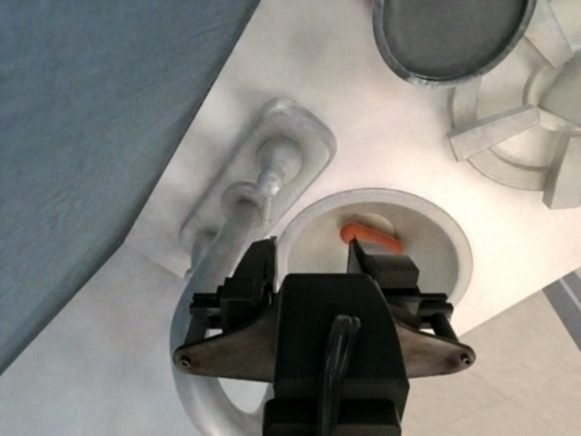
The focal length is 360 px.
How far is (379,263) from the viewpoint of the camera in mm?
134

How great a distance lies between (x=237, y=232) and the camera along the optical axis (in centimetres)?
22.8

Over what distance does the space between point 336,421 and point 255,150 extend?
0.199 meters

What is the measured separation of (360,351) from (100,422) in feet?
0.750

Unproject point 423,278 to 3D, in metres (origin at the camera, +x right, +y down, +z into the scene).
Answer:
(0.126, 0.057, 0.339)

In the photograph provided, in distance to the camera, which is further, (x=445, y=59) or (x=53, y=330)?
(x=53, y=330)

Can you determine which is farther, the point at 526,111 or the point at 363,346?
the point at 526,111

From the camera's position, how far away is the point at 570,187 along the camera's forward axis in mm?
219

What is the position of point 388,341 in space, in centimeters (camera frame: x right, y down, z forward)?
(2.2, 2.8, 8.2)

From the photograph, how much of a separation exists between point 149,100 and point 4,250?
75 millimetres

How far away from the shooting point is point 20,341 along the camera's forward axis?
213 mm

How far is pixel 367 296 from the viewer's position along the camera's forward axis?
9.6cm

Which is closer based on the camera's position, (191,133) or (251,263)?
(251,263)

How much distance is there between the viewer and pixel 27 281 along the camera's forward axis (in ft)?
0.497

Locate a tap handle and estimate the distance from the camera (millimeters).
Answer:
(273, 168), 214 millimeters

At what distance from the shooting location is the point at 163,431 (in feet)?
0.816

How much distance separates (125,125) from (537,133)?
235 mm

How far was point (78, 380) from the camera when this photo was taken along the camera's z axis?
0.239 metres
